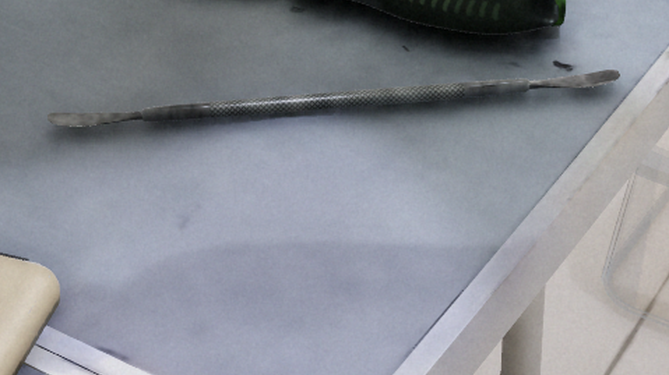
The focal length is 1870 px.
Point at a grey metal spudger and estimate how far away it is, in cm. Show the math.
Location: (215, 110)
Edges: (50, 122), (618, 77)
Span in pixels = √((618 - 50)² + (122 - 77)²) = 570 px
Physical span ≈ 16.1 cm
Distance from the camera = focal length · physical span / span in pixels = 1870 · 16.1 / 570 = 52.8 cm
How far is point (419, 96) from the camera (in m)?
0.526
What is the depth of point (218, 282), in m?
0.472
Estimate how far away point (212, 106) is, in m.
0.522
